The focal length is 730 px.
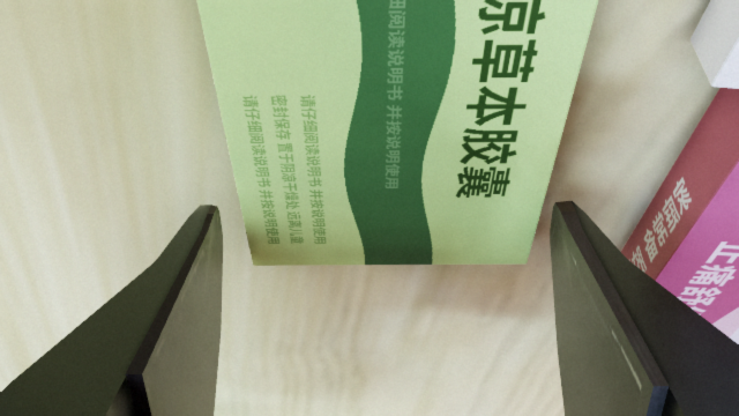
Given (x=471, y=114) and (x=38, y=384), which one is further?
(x=471, y=114)

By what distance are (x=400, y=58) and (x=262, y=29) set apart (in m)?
0.026

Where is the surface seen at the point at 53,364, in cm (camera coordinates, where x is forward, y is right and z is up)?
(12.8, -5.6, -2.8)

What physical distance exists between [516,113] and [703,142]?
0.186ft

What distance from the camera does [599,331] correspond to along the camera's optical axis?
0.488 feet

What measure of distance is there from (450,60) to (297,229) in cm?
6.1

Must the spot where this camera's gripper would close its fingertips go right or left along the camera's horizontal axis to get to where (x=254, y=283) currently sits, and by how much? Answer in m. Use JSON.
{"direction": "left", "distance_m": 0.041}

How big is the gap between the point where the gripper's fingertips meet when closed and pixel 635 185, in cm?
6.9

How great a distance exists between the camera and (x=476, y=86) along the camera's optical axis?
5.67 inches

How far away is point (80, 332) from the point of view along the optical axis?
13.6 cm

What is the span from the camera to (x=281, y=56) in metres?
0.138

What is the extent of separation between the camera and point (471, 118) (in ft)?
0.494

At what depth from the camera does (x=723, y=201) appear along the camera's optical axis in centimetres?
17.1

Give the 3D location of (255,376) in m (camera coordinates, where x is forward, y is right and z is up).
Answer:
(0.278, -0.043, -0.064)

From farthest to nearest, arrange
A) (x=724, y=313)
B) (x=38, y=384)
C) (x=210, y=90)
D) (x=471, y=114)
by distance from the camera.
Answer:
(x=724, y=313) > (x=210, y=90) > (x=471, y=114) > (x=38, y=384)

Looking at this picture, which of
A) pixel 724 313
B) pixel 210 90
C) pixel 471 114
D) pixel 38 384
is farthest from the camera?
pixel 724 313

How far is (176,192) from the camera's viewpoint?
0.649 feet

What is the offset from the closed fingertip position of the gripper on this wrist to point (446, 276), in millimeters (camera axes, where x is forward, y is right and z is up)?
(42, 19, -11)

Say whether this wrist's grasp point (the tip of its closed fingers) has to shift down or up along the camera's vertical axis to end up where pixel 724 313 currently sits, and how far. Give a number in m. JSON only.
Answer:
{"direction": "down", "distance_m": 0.020}

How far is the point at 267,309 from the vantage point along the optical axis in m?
0.242

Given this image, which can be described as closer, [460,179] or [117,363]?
[117,363]

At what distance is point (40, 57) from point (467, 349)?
0.559 ft

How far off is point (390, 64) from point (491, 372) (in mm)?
170

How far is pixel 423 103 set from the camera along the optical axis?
0.483 feet

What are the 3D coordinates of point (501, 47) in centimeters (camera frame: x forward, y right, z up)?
(13.7, 2.5, 3.0)

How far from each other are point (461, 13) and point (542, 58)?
0.019 metres

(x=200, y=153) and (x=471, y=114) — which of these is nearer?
(x=471, y=114)
